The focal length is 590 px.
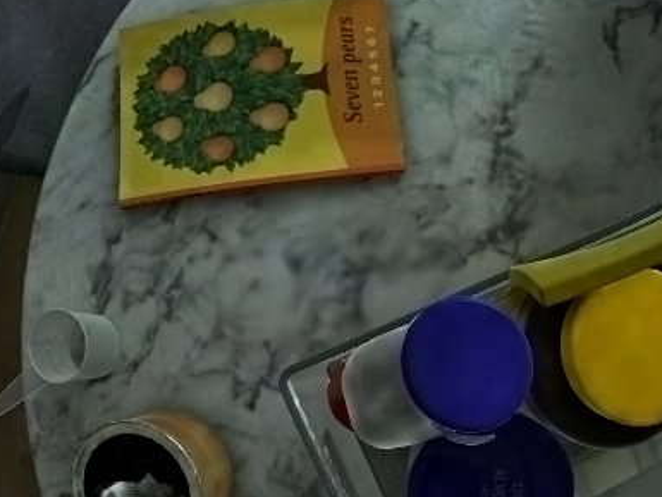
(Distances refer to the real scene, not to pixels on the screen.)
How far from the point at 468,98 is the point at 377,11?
0.283 feet

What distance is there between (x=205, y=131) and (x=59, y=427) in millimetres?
230

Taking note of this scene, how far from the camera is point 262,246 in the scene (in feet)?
1.231

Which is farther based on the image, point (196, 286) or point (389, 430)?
point (196, 286)

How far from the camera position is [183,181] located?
38.0 cm

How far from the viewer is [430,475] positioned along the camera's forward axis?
274 millimetres

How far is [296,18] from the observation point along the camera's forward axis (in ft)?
1.251

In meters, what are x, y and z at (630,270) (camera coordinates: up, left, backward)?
(-0.006, -0.103, -0.185)

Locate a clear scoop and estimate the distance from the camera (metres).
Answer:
(93, 337), 0.340 metres

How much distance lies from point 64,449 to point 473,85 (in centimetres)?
37.9

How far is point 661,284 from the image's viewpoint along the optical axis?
0.183 m

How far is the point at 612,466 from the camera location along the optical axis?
30.5 centimetres

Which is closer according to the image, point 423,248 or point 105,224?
point 423,248

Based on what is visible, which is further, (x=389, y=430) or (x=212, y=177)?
(x=212, y=177)

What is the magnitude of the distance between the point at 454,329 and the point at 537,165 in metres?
0.232

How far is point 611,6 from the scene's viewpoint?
37.4 centimetres

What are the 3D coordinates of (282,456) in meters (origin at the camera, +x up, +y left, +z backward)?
(-0.130, 0.031, -0.352)

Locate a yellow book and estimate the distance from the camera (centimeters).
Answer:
(215, 107), 38.4 centimeters

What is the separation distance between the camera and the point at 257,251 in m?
0.375
